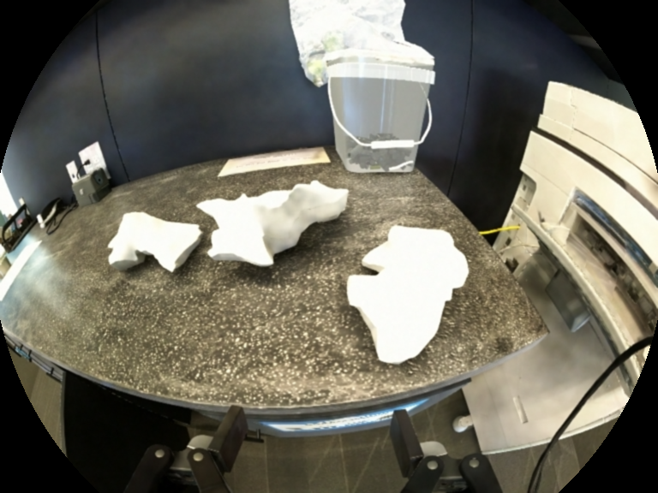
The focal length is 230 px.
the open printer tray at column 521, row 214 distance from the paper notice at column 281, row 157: 53.2 cm.
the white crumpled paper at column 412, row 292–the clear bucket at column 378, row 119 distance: 34.2 cm.
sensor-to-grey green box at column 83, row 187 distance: 44.5 cm.
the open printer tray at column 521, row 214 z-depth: 23.0 cm.
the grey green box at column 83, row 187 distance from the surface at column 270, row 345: 86.3 cm.
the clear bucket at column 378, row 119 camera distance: 37.7 cm.
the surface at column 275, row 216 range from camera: 20.0 cm.
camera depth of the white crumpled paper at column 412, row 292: 16.8 cm.
